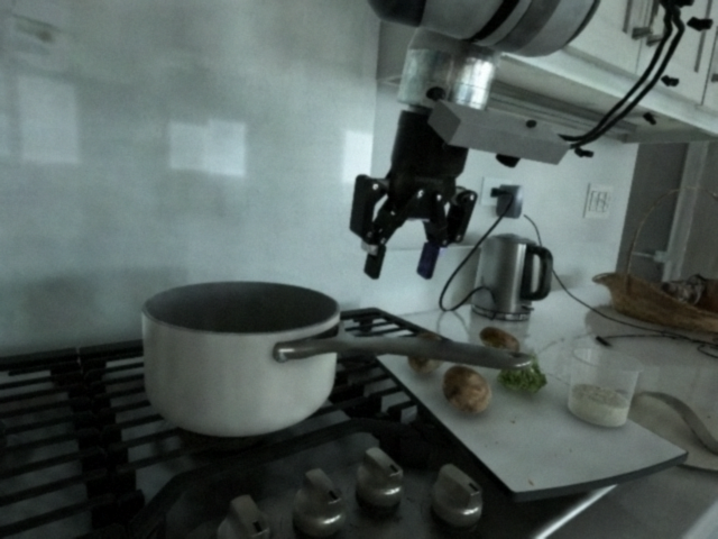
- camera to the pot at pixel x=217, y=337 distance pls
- around 37.4cm
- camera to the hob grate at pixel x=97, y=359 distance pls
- around 56.4cm
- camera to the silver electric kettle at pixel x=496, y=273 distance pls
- around 103.0cm
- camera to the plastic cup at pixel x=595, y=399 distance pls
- around 47.1cm
